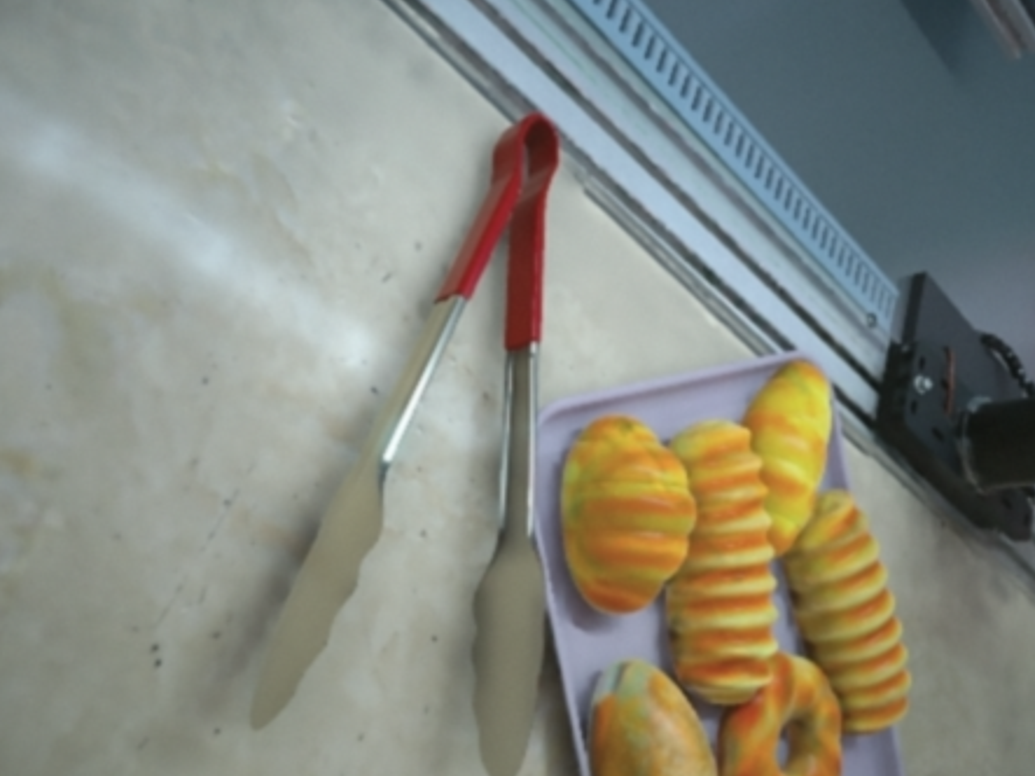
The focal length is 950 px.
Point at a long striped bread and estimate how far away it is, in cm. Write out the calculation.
Position in the image: (874, 695)
Opposite edges: (796, 626), (894, 599)
Span in pixels = √((894 - 796)² + (626 - 599)²) = 102 px
Actual span ≈ 5.9 cm
Distance = focal length × actual span / span in pixels = 950 × 5.9 / 102 = 55.0 cm
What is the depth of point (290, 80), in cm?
38.5
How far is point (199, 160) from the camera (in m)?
0.356
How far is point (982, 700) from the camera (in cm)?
71.8
